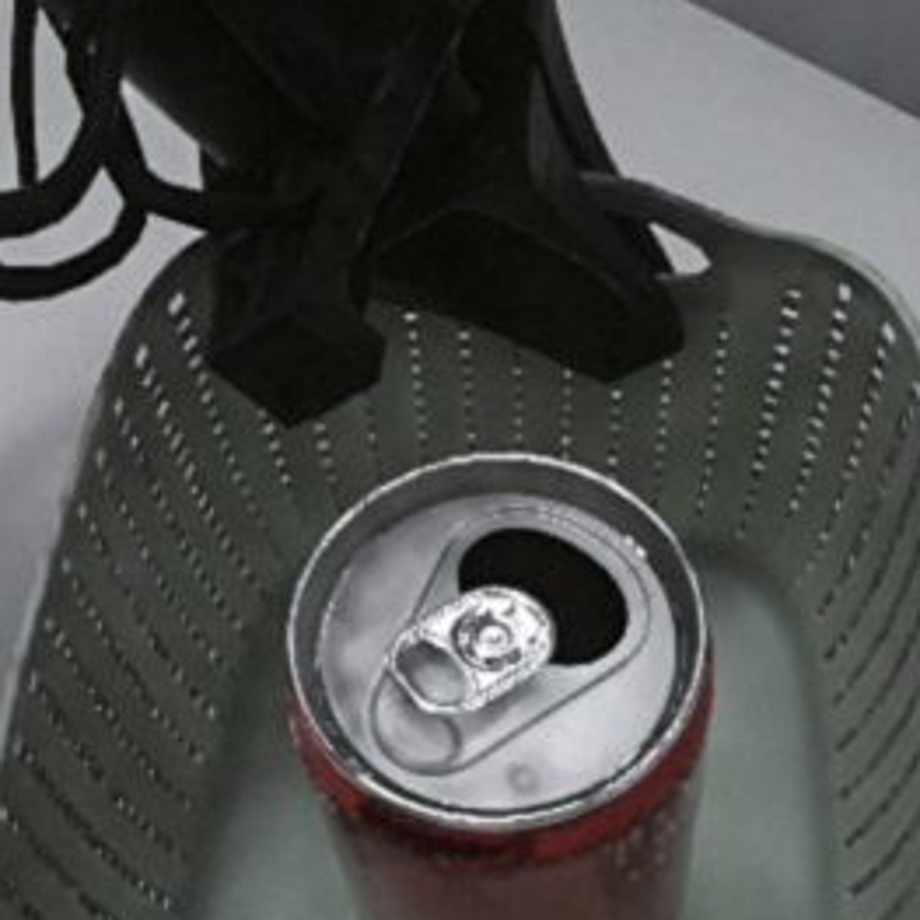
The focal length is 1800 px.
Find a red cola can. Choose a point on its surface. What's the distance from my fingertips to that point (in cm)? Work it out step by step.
Where the fingertips would meet: at (466, 859), depth ≈ 12.5 cm
Red cola can: at (550, 802), depth ≈ 22.3 cm
Ahead = object depth - fingertip depth = 22.3 - 12.5 = 9.8 cm
Right of the fingertips ≈ 0.6 cm
Down from the fingertips ≈ 0.7 cm
Distance = sqrt(ahead^2 + right^2 + down^2) = sqrt(9.8^2 + 0.6^2 + 0.7^2) = 9.8 cm
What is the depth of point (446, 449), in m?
0.391
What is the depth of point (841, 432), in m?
0.359
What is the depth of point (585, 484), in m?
0.242
